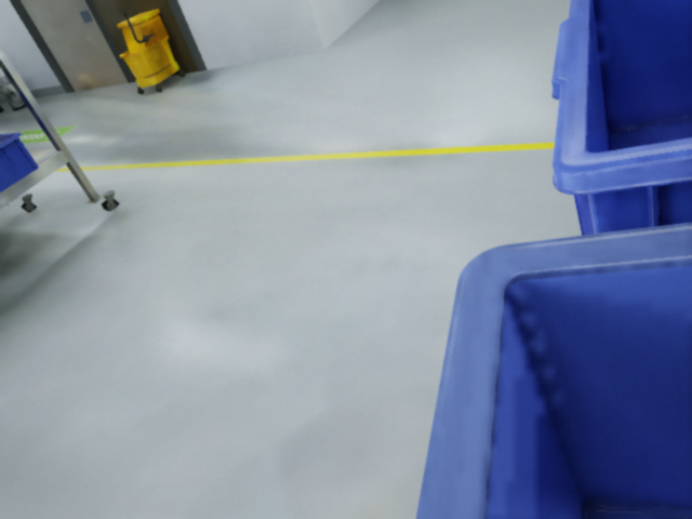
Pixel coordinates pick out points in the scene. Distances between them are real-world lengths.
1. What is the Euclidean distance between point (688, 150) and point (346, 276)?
1.54m
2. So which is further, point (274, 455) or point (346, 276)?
point (346, 276)
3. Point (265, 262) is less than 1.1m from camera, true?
no
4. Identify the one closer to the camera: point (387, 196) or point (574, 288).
point (574, 288)
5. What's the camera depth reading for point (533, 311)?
0.17m
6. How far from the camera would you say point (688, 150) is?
0.23m
